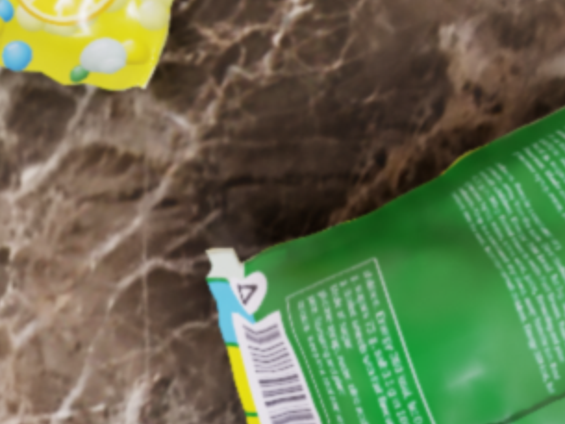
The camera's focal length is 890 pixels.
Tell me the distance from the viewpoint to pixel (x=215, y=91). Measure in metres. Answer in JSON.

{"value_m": 0.232}

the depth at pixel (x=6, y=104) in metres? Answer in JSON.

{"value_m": 0.229}

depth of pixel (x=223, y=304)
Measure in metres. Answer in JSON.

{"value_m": 0.207}

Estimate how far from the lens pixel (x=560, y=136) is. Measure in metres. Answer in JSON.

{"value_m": 0.205}

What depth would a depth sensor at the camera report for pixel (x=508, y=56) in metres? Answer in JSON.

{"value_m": 0.236}

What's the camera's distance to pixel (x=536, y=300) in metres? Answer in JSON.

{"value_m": 0.195}

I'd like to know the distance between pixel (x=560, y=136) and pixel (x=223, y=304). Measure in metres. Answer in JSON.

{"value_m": 0.084}

